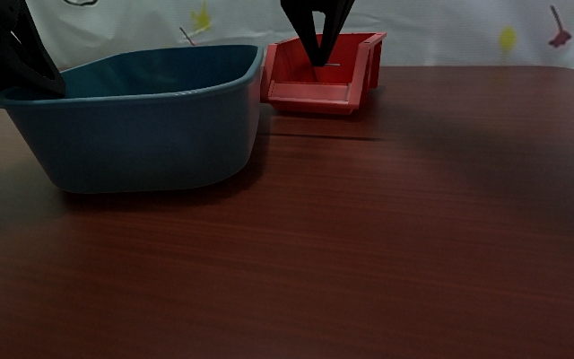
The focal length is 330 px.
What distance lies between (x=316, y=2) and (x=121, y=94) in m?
0.22

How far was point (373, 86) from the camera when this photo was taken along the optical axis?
42.5cm

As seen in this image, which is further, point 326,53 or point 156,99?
point 326,53

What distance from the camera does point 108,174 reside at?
0.695 feet

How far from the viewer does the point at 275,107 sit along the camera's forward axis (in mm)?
374

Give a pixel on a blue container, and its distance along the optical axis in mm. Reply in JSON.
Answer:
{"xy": [208, 90], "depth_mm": 188}

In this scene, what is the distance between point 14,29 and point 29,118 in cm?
8.3

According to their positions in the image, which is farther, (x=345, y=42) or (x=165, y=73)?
(x=345, y=42)

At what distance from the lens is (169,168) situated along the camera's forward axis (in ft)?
0.69

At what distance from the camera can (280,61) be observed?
1.226ft

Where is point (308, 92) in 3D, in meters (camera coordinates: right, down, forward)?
(0.022, -0.089, 0.345)

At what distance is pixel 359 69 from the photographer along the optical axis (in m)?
0.33

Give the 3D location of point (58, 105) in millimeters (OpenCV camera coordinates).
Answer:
(-125, -40, 182)

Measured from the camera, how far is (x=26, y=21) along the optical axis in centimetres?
22.3

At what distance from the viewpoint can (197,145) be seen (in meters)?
0.20

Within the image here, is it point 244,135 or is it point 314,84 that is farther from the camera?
point 314,84

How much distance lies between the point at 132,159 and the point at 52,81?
0.11 m

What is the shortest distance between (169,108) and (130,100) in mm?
20
